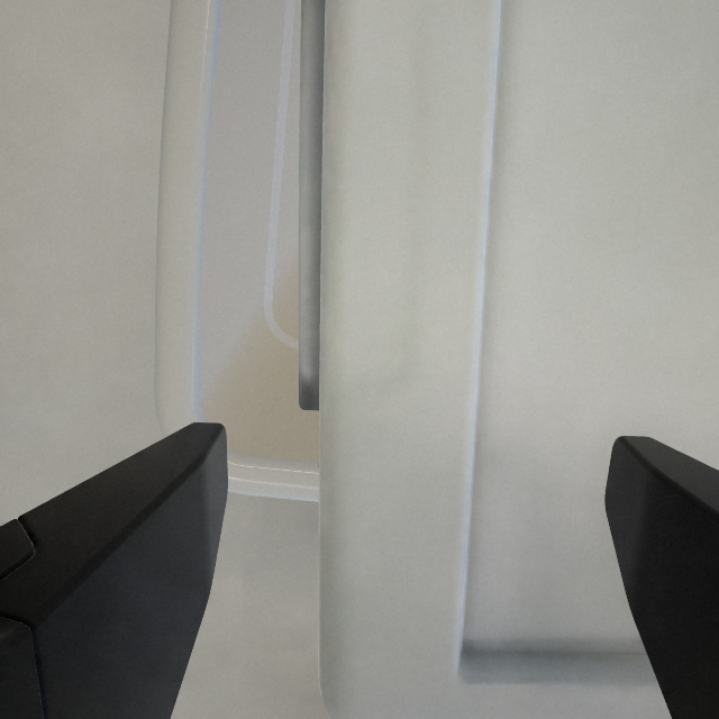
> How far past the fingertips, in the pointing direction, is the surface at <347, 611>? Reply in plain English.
The gripper's remaining advance to be level with the surface at <347, 611> is 1.9 centimetres.
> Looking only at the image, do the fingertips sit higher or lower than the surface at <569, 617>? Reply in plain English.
In the image, the fingertips appear higher than the surface at <569, 617>.
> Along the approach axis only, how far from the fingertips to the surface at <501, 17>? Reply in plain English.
Counting only the direction the gripper points, the surface at <501, 17> is ahead of the jaw tips by 3.8 centimetres.
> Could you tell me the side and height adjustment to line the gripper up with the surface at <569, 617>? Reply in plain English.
For a straight-on approach to the surface at <569, 617>, shift the end effector 2.9 centimetres to the right and 4.3 centimetres down.
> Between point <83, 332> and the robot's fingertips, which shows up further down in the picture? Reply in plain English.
The robot's fingertips are further down in the picture.
